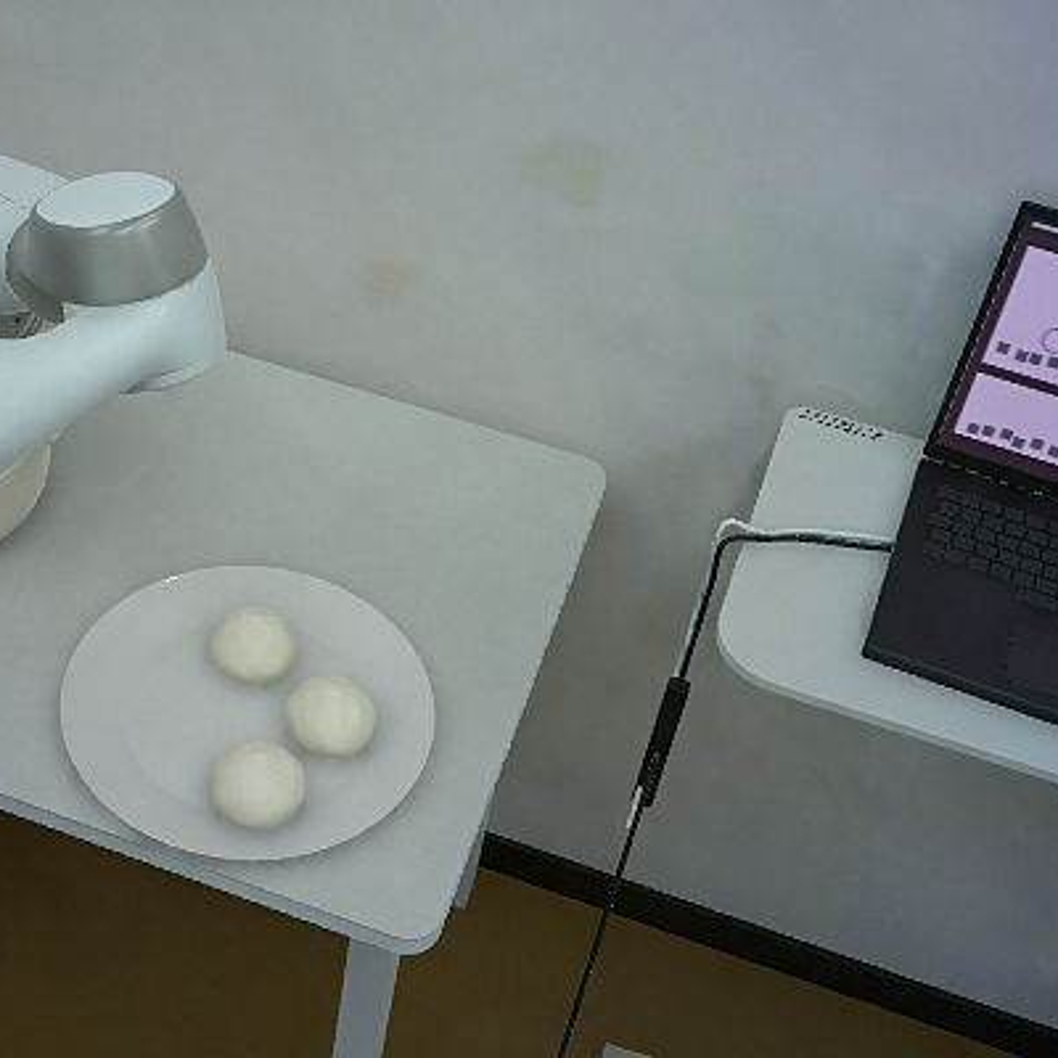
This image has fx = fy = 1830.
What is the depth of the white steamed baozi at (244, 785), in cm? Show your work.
Real size ≈ 7.3 cm
Endpoints: (212, 785), (303, 785)
Size in the image = 303 − 212 = 91 px
Depth = focal length × real size / size in the image = 1830 × 7.3 / 91 = 146.8 cm
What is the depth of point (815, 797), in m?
2.067
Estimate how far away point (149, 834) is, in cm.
145.3
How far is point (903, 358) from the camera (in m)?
1.646
